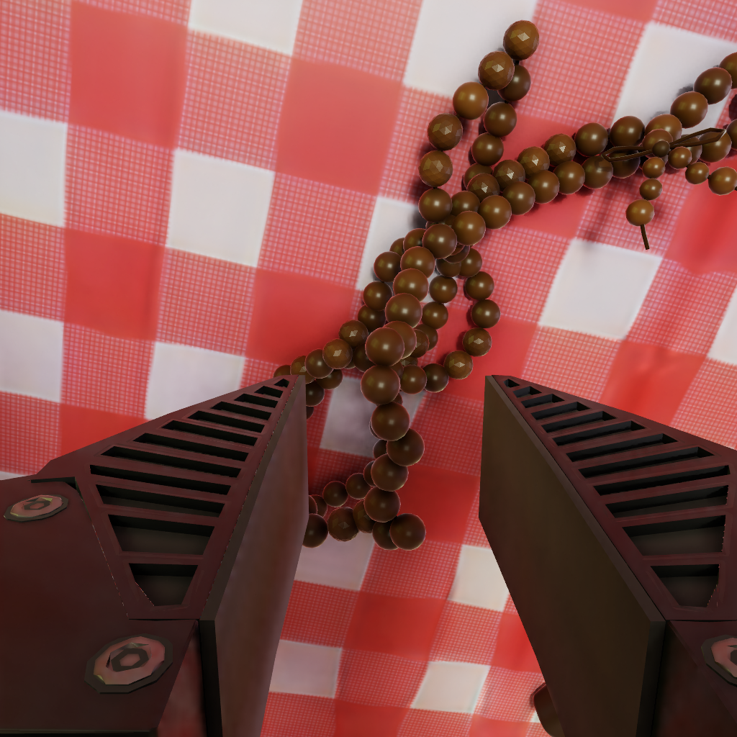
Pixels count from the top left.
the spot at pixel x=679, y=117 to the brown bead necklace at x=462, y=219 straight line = 6 cm
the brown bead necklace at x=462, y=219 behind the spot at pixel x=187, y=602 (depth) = 10 cm
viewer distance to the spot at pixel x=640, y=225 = 14 cm
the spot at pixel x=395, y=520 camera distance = 14 cm
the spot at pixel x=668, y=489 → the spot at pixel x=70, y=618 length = 6 cm
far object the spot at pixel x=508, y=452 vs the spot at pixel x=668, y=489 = the spot at pixel x=508, y=452
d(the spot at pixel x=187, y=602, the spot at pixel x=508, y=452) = 6 cm
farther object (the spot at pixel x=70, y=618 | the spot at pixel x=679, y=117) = the spot at pixel x=679, y=117
